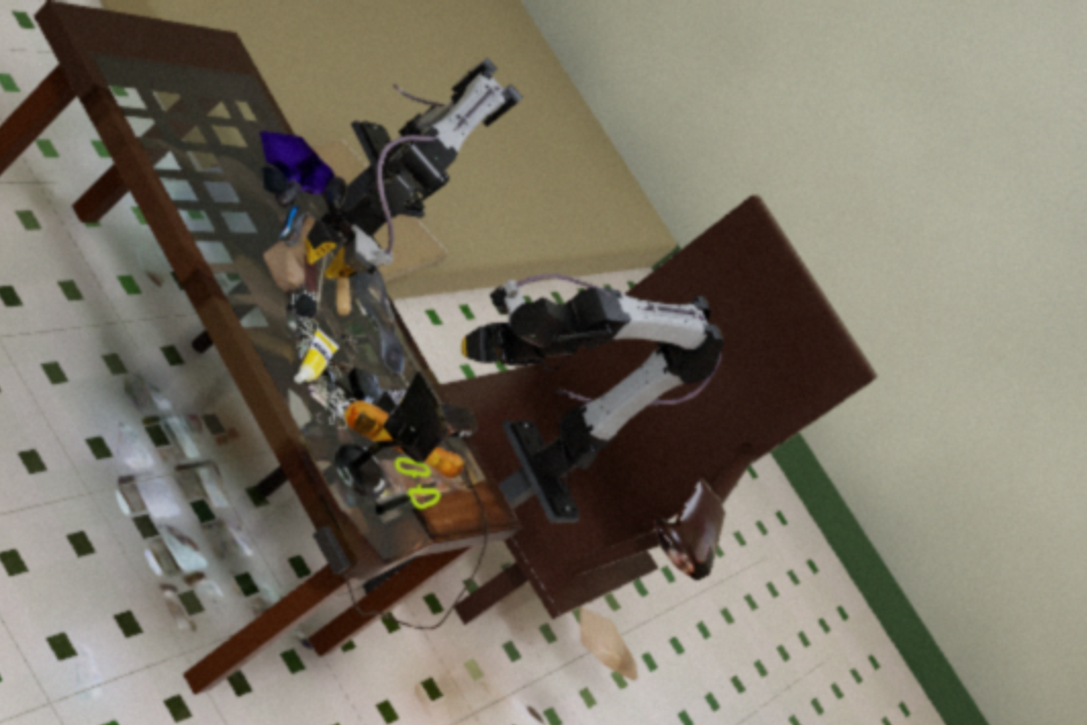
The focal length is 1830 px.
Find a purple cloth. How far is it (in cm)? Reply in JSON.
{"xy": [291, 160], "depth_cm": 318.2}
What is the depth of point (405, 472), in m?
2.964
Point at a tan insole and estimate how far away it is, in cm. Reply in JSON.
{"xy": [289, 270], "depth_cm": 301.7}
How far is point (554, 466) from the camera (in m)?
3.278
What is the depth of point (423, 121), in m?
3.368
